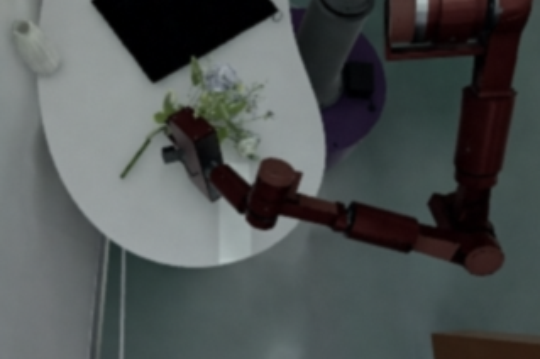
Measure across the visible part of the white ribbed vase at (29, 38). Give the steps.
Physical size ≈ 11.9 cm
Edge pixels: (17, 20), (51, 72)
Apparent size = √((51 - 17)² + (72 - 20)²) = 62 px
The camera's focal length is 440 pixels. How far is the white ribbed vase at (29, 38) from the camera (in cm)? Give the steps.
Depth = focal length · physical size / apparent size = 440 · 11.9 / 62 = 84.5 cm
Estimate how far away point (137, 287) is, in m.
1.521
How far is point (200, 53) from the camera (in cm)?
96.9
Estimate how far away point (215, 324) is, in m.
1.525
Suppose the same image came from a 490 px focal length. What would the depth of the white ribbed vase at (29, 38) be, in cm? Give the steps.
Depth = focal length · physical size / apparent size = 490 · 11.9 / 62 = 94.0 cm
